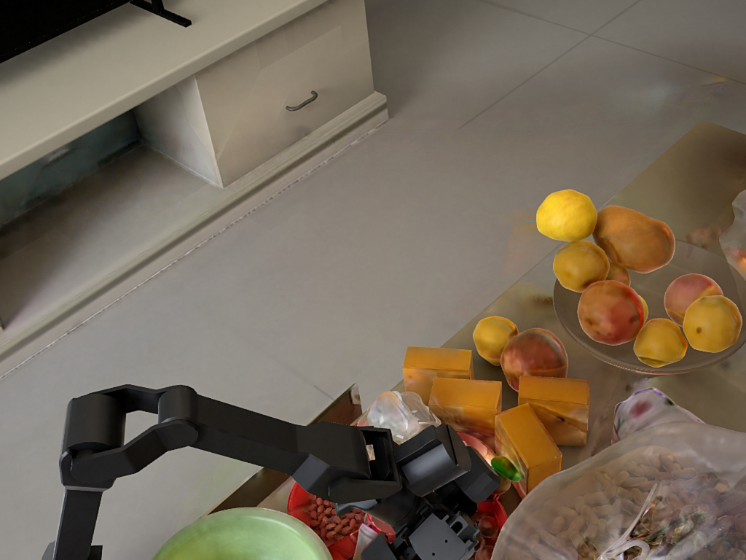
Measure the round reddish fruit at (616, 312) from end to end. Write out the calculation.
Actual span ≈ 8.9 cm
Opposite edges: (577, 312), (644, 312)
Span in the image = 644 - 577 = 67 px
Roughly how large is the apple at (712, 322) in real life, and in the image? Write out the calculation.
Actual span ≈ 7.3 cm
Opposite edges: (686, 336), (738, 310)
Span in the image = sqrt((738 - 686)^2 + (336 - 310)^2) = 58 px
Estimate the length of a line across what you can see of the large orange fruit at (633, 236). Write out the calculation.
Actual span ≈ 8.4 cm
Opposite edges: (622, 266), (643, 214)
Span in the image = sqrt((643 - 622)^2 + (266 - 214)^2) = 56 px
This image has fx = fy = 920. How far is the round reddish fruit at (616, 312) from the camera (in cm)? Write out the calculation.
Depth = focal length * actual span / span in the image = 920 * 8.9 / 67 = 122.2 cm
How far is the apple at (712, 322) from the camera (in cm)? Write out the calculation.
Depth = focal length * actual span / span in the image = 920 * 7.3 / 58 = 115.8 cm
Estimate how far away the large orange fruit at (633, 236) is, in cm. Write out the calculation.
Depth = focal length * actual span / span in the image = 920 * 8.4 / 56 = 138.0 cm
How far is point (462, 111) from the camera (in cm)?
272.2
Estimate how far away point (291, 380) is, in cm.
200.6
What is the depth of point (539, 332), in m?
1.278
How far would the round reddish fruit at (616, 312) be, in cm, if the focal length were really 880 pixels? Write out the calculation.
Depth = focal length * actual span / span in the image = 880 * 8.9 / 67 = 116.9 cm
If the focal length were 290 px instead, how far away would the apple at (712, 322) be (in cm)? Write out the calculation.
Depth = focal length * actual span / span in the image = 290 * 7.3 / 58 = 36.5 cm
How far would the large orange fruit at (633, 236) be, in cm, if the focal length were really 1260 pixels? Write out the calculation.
Depth = focal length * actual span / span in the image = 1260 * 8.4 / 56 = 189.0 cm
